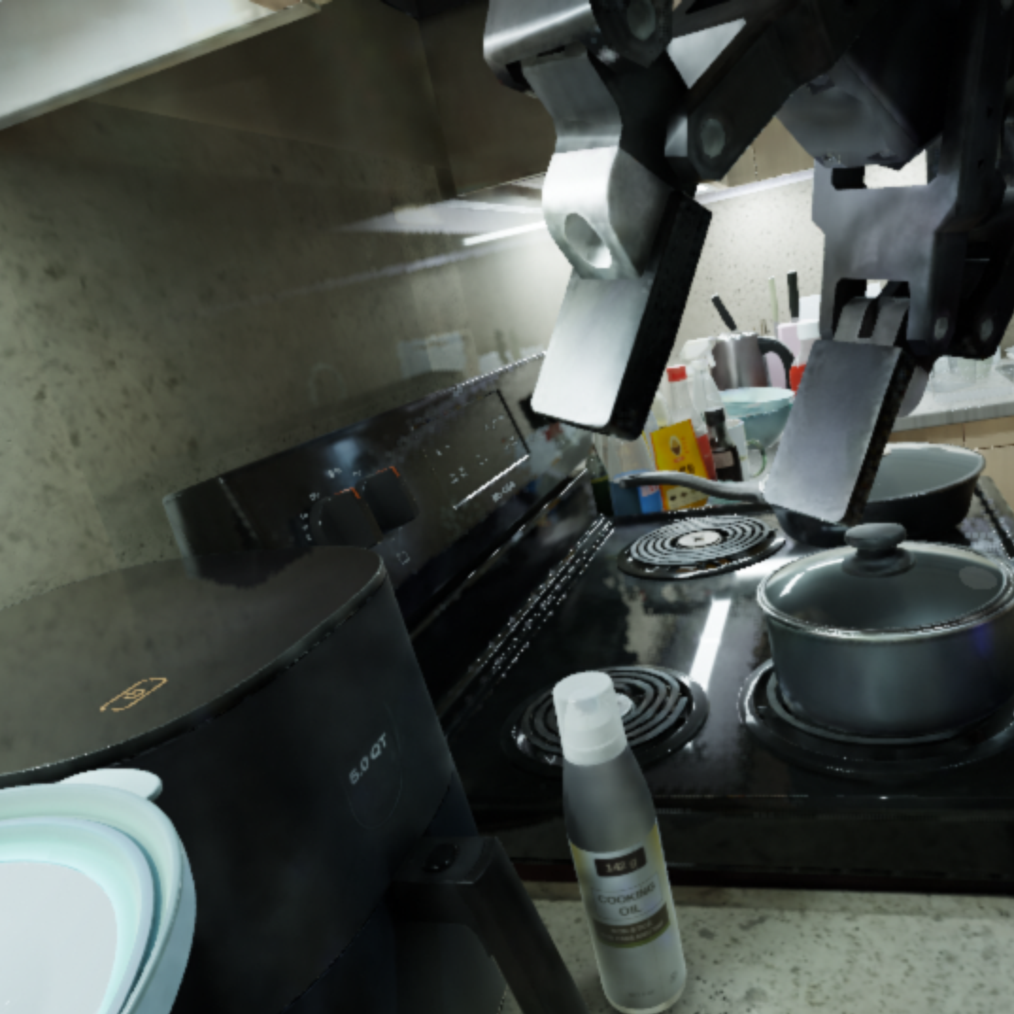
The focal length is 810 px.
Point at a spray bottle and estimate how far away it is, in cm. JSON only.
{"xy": [639, 935], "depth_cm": 46.4}
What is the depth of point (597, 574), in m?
1.094
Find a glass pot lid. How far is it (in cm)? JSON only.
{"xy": [839, 593], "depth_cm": 60.4}
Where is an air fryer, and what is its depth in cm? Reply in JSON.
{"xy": [412, 994], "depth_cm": 40.4}
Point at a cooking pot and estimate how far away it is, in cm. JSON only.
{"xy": [899, 697], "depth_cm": 57.0}
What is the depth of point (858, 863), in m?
0.536
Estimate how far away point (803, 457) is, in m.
0.175
